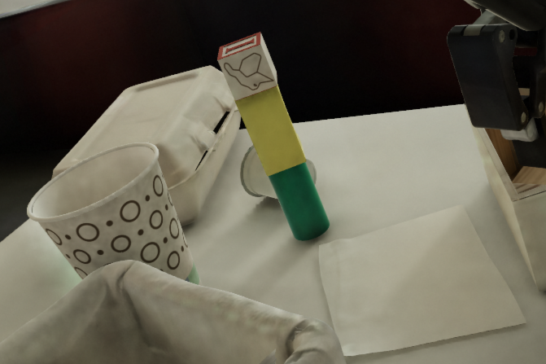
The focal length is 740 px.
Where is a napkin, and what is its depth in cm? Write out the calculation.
Position in the image: (456, 293)
Endpoints: (328, 307), (493, 263)
Span in the image = sqrt((493 - 328)^2 + (307 - 263)^2) = 171 px
True span: about 10.3 cm
Distance from the camera = focal length * true span / span in the image = 740 * 10.3 / 171 = 44.6 cm
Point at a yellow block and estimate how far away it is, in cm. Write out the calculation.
Position in the image: (280, 139)
Endpoints: (250, 139), (292, 122)
Span in the image = sqrt((292 - 250)^2 + (139 - 122)^2) = 45 px
True span: about 3.0 cm
Distance from the camera = focal length * true span / span in the image = 740 * 3.0 / 45 = 49.3 cm
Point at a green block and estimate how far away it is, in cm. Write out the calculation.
Position in the image: (293, 182)
Endpoints: (282, 210), (319, 196)
Span in the image = sqrt((319 - 282)^2 + (210 - 196)^2) = 40 px
True span: about 2.8 cm
Distance from the camera = focal length * true span / span in the image = 740 * 2.8 / 40 = 51.8 cm
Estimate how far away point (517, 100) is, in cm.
37.4
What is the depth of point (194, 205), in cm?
61.6
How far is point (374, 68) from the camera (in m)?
1.27
